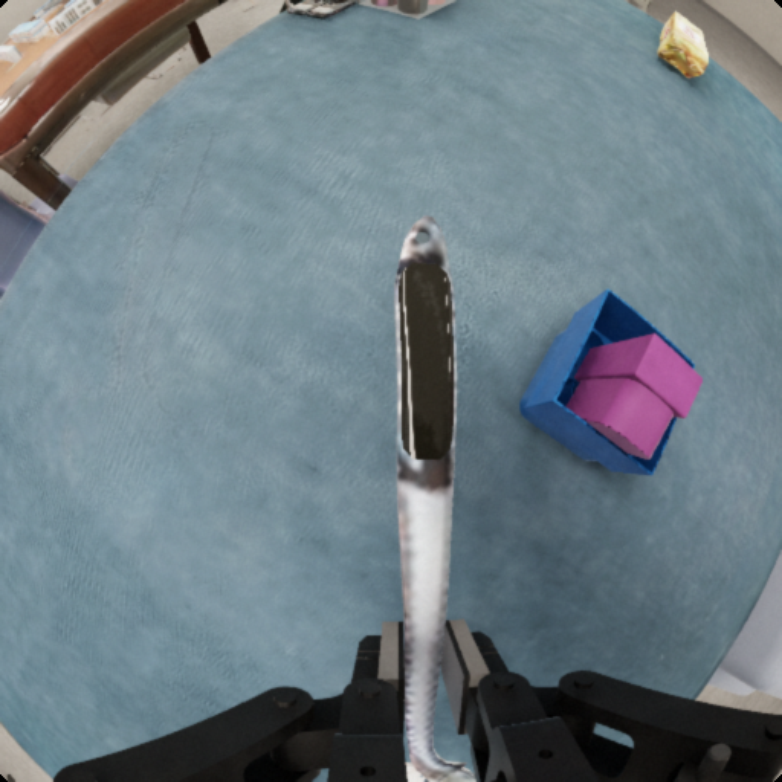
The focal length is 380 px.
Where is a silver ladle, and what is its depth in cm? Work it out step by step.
Pixel: (431, 316)
Edges: (397, 501), (451, 498)
Span in pixels = sqrt((451 - 397)^2 + (501 - 498)^2) = 54 px
Real span: about 1.6 cm
Depth = focal length * real span / span in pixels = 380 * 1.6 / 54 = 11.3 cm
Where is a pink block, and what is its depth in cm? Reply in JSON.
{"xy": [630, 381], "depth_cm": 12.2}
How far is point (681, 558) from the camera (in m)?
0.185
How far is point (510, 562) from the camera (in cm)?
18.7
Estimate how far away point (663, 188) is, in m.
0.224
